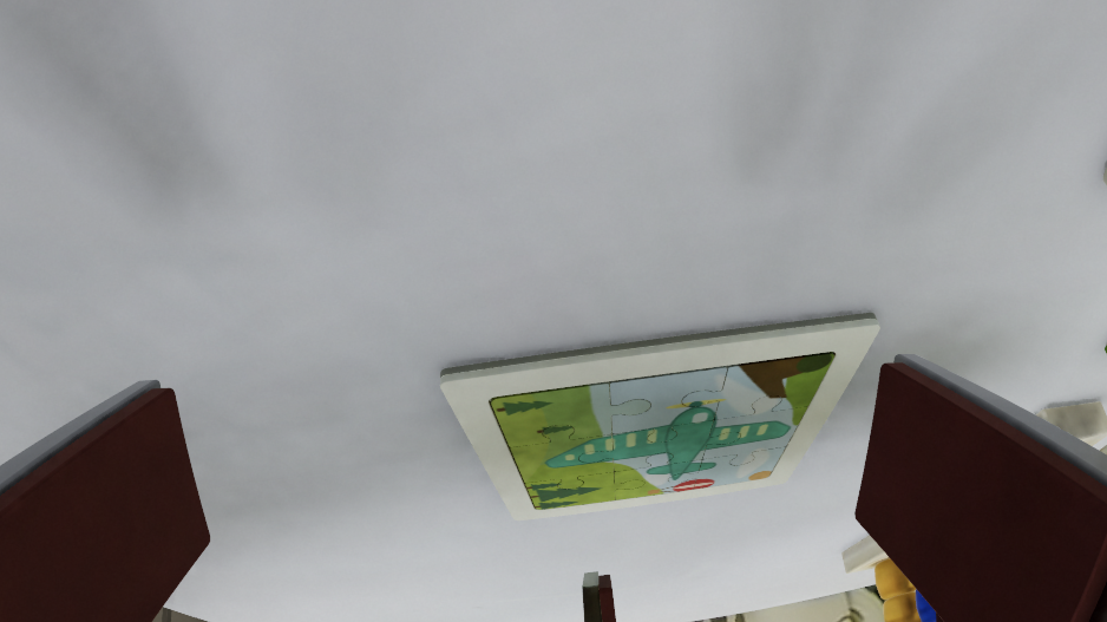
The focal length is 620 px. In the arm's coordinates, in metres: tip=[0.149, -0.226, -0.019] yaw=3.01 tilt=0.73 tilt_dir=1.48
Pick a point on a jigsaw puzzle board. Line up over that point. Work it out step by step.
Jigsaw puzzle board: at (644, 359)
Where the gripper would land: (510, 199)
Gap right in the image ≈ 0.028 m
Gap up in the image ≈ -0.046 m
Image right, in the arm's axes = (cos(yaw), sin(yaw)) = (cos(3.01), sin(3.01)) = (-0.991, 0.131)
Image up, in the arm's axes = (-sin(yaw), cos(yaw)) = (-0.131, -0.991)
Move = gap right · image right + gap up · image up = 0.028 · (-0.991, 0.131) + (-0.046) · (-0.131, -0.991) = (-0.022, 0.049) m
New position = tip + move = (0.149, -0.226) + (-0.022, 0.049) = (0.127, -0.177) m
Distance to move = √((-0.022)² + 0.049²) = 0.054 m
Already lined up (within 0.02 m)? 0.054 ≥ 0.02, so no
